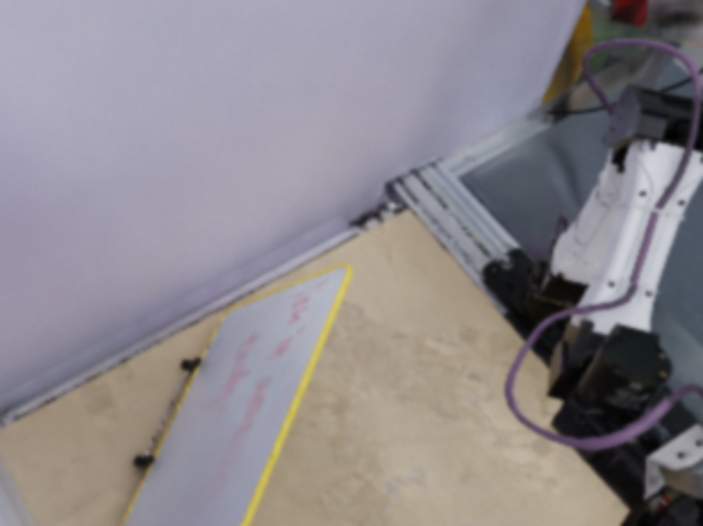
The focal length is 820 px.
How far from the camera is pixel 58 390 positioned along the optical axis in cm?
108.3

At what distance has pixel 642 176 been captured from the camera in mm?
807

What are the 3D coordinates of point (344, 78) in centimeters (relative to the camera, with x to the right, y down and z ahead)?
(-1.3, -21.9, 103.4)

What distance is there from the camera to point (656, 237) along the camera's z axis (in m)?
0.804

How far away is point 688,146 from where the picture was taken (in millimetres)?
785

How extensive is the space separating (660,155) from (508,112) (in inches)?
23.89

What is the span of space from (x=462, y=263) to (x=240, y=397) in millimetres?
451

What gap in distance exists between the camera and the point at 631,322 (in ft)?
2.648

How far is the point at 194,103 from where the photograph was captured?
0.891m

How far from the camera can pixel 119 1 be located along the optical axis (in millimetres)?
728

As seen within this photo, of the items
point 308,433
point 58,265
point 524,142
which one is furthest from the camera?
point 524,142

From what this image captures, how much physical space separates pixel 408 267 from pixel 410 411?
229 mm

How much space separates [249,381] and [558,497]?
17.09 inches

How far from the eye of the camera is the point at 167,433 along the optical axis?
40.32 inches

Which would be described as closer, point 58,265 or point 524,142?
point 58,265

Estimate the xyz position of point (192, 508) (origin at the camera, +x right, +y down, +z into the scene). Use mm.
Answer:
(-172, 266, 850)

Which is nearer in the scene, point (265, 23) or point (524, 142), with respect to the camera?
point (265, 23)
